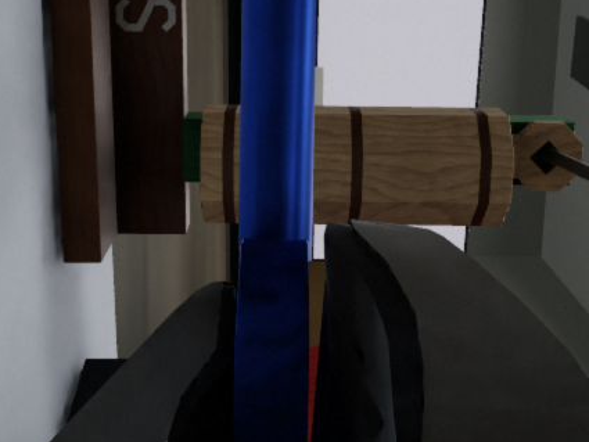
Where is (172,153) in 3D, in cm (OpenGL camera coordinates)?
(-4.9, 2.7, -37.9)

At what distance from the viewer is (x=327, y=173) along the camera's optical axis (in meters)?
0.338

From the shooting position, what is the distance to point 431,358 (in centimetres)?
8.3

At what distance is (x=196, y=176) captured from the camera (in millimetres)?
382

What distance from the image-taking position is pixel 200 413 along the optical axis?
10.5 centimetres

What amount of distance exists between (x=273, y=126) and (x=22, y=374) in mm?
223

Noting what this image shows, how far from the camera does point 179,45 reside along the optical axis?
36.7cm

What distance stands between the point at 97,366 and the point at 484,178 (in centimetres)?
17.3

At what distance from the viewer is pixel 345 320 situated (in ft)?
0.322

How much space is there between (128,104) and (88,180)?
43 mm

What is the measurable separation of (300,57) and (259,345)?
0.035 m

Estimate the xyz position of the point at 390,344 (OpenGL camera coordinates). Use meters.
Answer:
(0.008, -0.011, -0.084)

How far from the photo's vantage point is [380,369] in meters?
0.092

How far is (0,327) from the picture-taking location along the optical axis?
284 mm

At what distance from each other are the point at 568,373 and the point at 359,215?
0.268 metres

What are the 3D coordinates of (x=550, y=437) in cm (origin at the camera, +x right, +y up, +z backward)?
(2.2, -1.9, -8.2)

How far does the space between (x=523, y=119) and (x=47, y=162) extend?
18.7 cm

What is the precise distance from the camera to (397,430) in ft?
0.270
